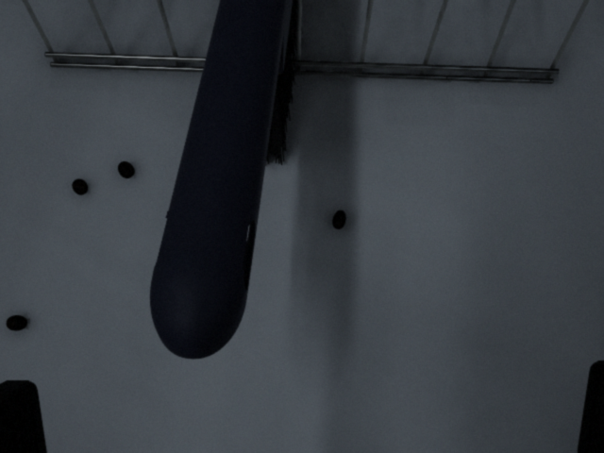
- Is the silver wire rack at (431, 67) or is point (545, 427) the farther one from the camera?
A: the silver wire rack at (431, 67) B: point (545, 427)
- A: the silver wire rack at (431, 67)
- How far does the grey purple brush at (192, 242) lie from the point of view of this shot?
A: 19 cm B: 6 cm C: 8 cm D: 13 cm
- A: 19 cm
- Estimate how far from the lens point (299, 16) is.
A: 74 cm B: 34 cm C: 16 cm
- B: 34 cm
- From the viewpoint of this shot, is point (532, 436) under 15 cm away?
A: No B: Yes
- A: No
